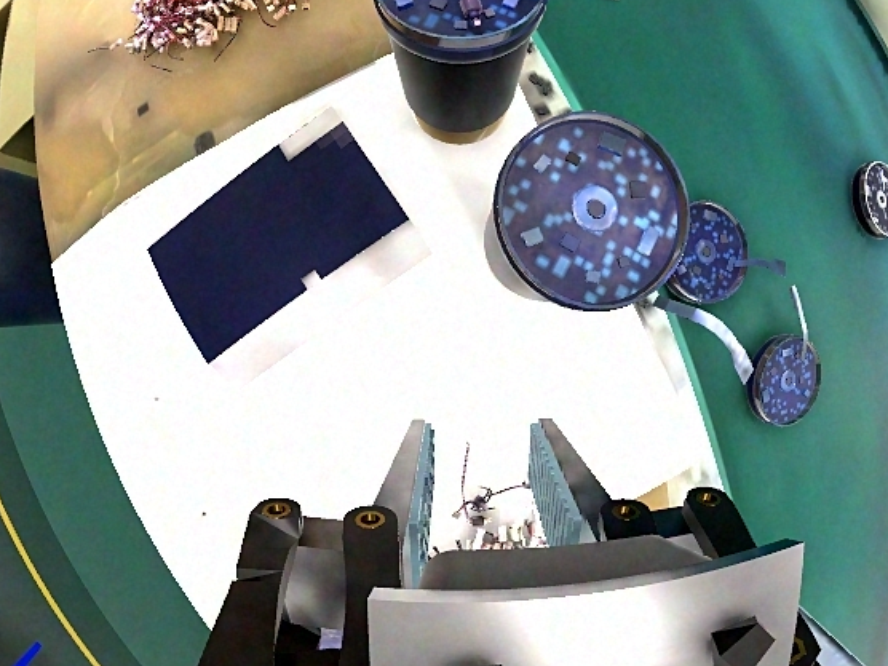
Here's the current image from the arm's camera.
> Say the depth of the dark rectangular panel at (245, 249). Round it.
24 cm
> Check the distance from my fingertips to the point at (323, 353). Round it.
14 cm
> Which horizontal and vertical shift centers the end effector on the dark rectangular panel at (245, 249)? Round it.
Left: 13 cm, up: 7 cm
> Is the point at (334, 412) on the gripper's line, within 4 cm? Reply YES or NO.
NO
